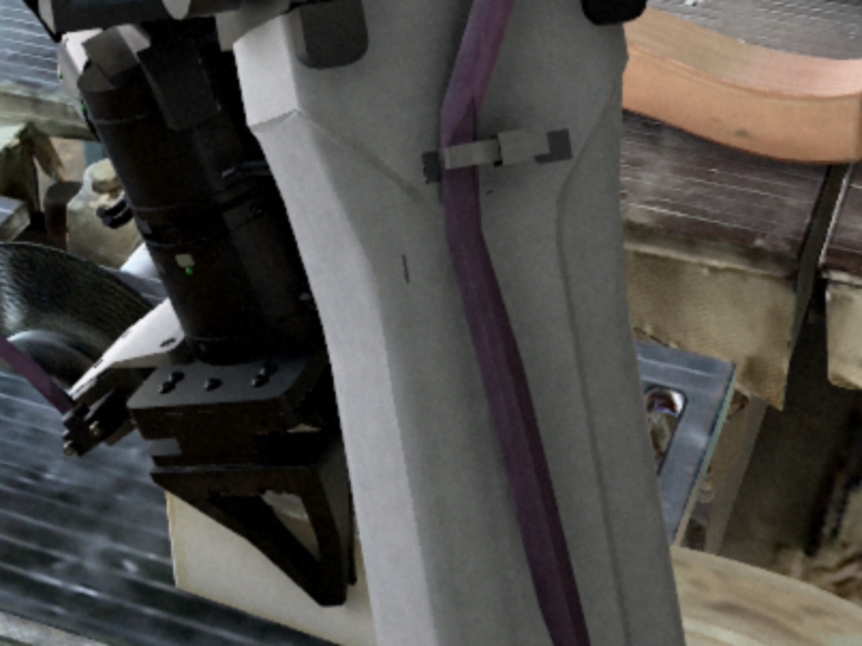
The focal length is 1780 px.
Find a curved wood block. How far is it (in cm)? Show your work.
Pixel: (706, 69)
Endpoints: (738, 149), (759, 47)
Size in the image = sqrt((759 - 738)^2 + (149 - 47)^2) = 104 px
Actual size: about 5.8 cm
Distance = focal length * actual size / size in the image = 1780 * 5.8 / 104 = 99.3 cm
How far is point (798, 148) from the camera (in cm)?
92.4
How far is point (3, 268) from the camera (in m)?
0.83
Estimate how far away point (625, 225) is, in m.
0.89
